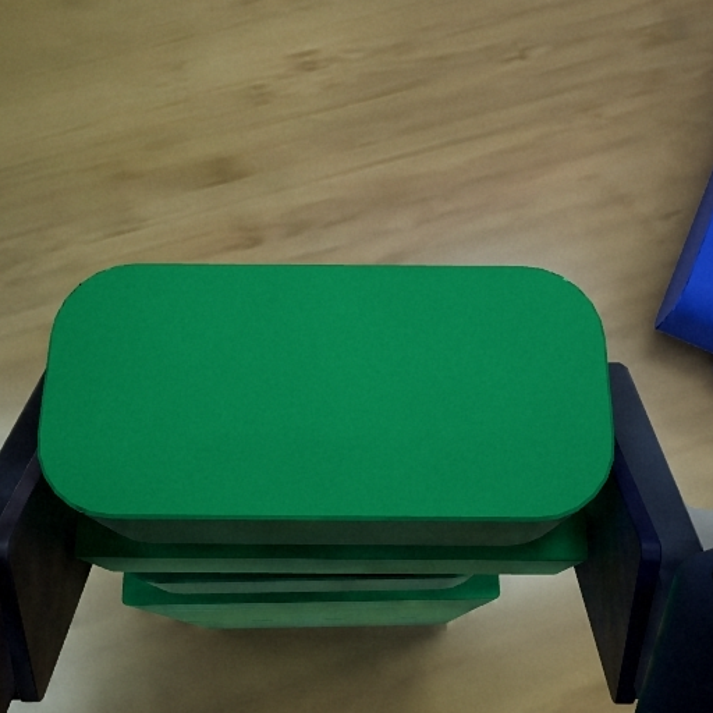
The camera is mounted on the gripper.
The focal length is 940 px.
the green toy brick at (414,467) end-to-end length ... 2.3 in
